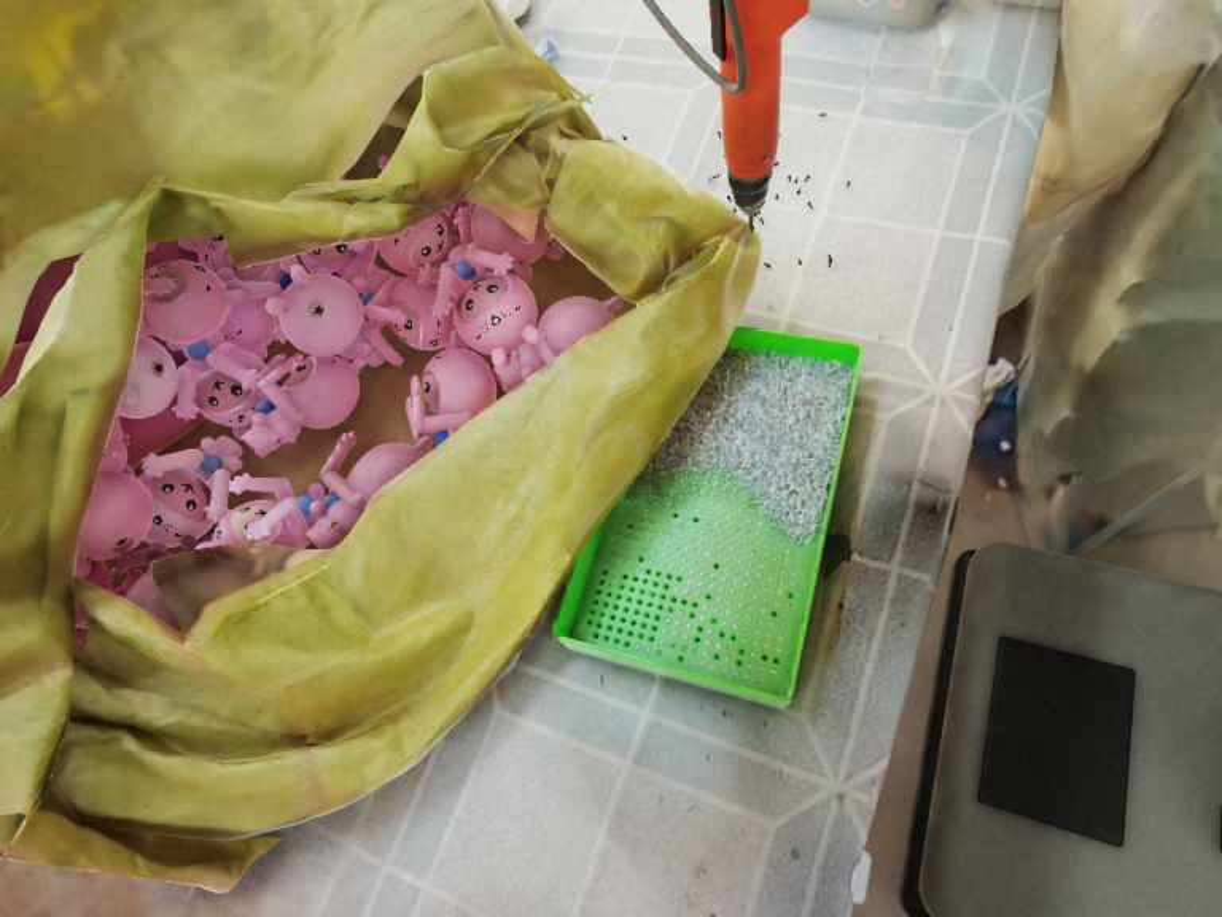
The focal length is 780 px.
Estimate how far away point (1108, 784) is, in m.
0.880
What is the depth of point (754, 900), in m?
0.435
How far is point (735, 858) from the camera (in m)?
0.445
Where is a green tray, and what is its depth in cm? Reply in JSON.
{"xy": [747, 600], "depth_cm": 49.7}
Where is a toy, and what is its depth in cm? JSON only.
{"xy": [484, 317], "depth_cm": 53.6}
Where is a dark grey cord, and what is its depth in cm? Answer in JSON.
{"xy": [694, 58], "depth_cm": 42.1}
